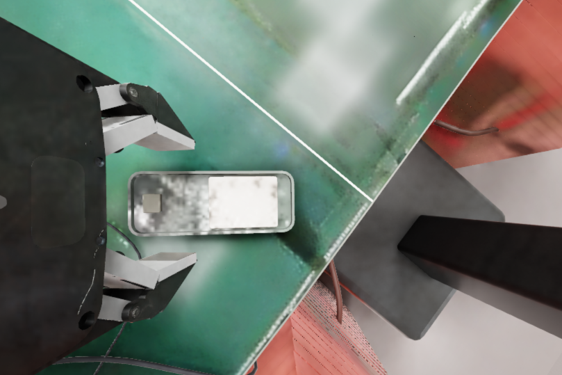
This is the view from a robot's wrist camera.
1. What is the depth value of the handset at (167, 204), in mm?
165 millimeters.
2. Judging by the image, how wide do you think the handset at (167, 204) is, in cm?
roughly 4.7 centimeters
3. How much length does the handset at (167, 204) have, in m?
Estimated 0.122 meters.
